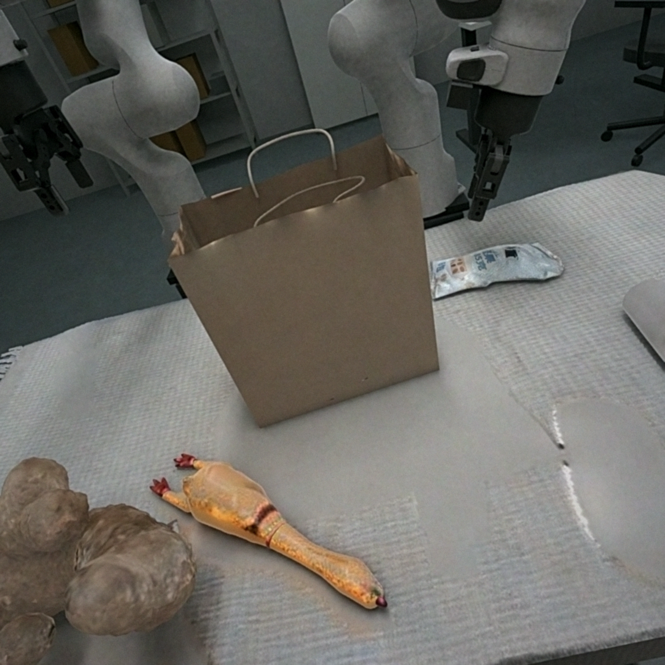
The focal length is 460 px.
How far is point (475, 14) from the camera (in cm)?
53.2
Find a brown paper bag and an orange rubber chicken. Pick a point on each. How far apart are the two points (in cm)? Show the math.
Brown paper bag: pixel (340, 257), depth ≈ 50.5 cm
Orange rubber chicken: pixel (229, 510), depth ≈ 49.7 cm
Gap across the image ≈ 29.8 cm
Depth gap = 50.5 - 49.7 = 0.8 cm
Straight-line distance = √(gap across the image² + depth gap²) = √(29.8² + 0.8²) = 29.8 cm
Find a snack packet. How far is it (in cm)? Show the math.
Pixel: (460, 277)
Opposite edges: (433, 277), (557, 256)
Size in the image = √((557 - 433)² + (277 - 256)²) = 126 px
Real size ≈ 19.7 cm
Depth = focal length · real size / size in the image = 460 · 19.7 / 126 = 71.9 cm
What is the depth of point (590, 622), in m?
0.384
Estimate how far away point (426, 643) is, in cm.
40.2
